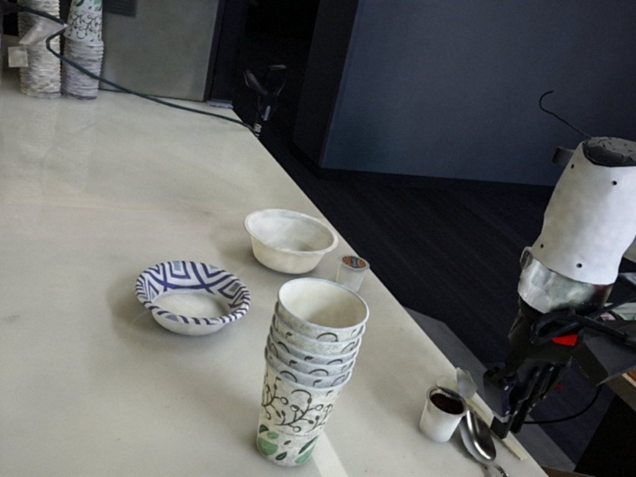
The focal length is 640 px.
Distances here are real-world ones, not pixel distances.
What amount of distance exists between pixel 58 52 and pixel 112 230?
70.4 cm

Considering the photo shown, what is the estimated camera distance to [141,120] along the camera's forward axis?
4.996 feet

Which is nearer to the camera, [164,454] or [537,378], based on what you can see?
[164,454]

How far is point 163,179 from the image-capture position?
1.234 metres

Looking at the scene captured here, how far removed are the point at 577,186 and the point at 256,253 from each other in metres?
0.539

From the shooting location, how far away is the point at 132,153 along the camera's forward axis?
132.1 cm

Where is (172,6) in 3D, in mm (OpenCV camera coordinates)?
(-372, -594, 1633)

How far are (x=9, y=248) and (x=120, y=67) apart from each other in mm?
897

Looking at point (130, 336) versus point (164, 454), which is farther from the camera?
point (130, 336)

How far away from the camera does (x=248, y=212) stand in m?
1.189

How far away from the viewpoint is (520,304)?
2.259 feet

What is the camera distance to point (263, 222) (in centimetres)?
107.1

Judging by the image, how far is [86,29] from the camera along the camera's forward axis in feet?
4.876

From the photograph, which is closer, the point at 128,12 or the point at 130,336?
the point at 130,336

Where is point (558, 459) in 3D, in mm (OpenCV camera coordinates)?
(801, 737, 2127)

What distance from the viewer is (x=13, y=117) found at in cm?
134.7

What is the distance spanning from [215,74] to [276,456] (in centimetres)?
132.9
